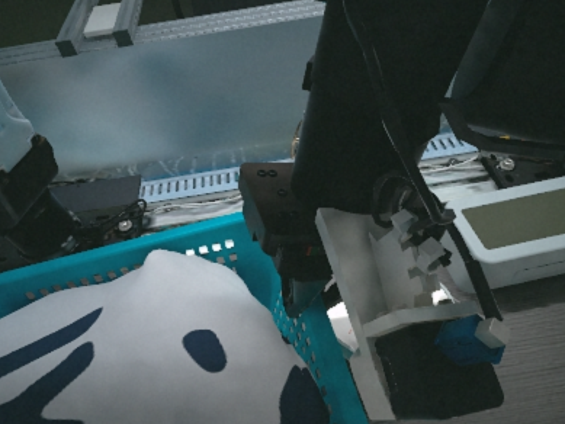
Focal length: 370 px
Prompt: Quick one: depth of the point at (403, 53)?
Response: 134 millimetres

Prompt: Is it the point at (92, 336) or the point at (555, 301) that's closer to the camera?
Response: the point at (92, 336)

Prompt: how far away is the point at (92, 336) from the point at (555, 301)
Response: 385 millimetres

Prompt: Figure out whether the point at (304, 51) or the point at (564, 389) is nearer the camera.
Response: the point at (564, 389)

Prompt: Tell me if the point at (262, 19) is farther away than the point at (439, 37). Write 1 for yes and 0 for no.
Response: 1

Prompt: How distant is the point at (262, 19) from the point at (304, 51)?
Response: 161 millimetres

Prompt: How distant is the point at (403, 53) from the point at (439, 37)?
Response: 12 millimetres

